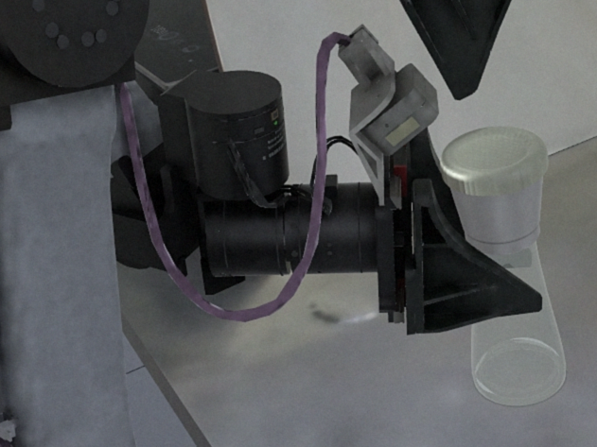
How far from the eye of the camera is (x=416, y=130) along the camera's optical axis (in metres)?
0.605

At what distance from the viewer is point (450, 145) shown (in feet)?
2.150

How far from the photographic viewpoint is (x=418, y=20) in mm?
529

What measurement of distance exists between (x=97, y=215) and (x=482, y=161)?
0.276 m

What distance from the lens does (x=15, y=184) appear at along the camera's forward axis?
40.5 cm

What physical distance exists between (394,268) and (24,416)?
0.272 meters

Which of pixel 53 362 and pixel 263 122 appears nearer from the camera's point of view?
pixel 53 362

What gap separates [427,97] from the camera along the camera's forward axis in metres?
0.603

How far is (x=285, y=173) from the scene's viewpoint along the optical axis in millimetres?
650

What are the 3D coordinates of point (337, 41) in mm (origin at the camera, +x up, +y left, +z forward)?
(104, -22, 613)

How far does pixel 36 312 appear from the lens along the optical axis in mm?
427

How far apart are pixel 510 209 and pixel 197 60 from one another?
55.2cm

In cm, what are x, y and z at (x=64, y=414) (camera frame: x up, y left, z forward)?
(-7.8, 9.5, 44.7)

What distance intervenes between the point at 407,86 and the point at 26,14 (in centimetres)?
27.9

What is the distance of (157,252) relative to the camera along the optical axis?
0.679 meters

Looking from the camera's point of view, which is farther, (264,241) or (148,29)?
(148,29)

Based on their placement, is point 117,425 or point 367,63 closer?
point 117,425

